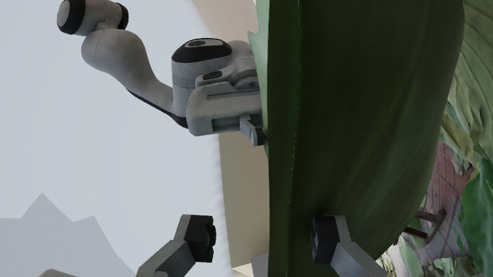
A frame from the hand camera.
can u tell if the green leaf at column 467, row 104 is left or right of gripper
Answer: right
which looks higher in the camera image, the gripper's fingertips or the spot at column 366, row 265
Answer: the gripper's fingertips
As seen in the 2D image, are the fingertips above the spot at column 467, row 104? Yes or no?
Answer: no
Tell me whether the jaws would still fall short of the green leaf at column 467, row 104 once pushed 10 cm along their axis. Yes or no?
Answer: yes
